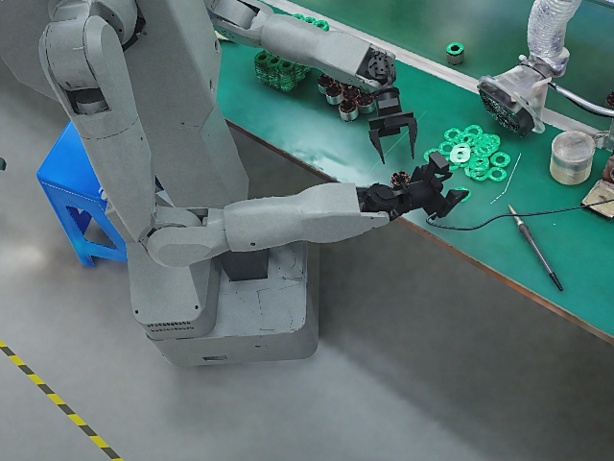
* **distance from camera to the soldering iron near (543, 260) (m):** 1.5
* **the round container near (568, 150) distance from lens (m):** 1.6
* **dist the soldering iron near (543, 260) to the round container near (568, 150) (m):** 0.3
* **the surface at (426, 372) distance from viewpoint (m):** 2.2
* **the surface at (39, 399) z distance from camera (m):** 2.4
* **the surface at (11, 420) observed depth (m):** 2.4
* **the surface at (484, 459) observed depth (m):** 2.0
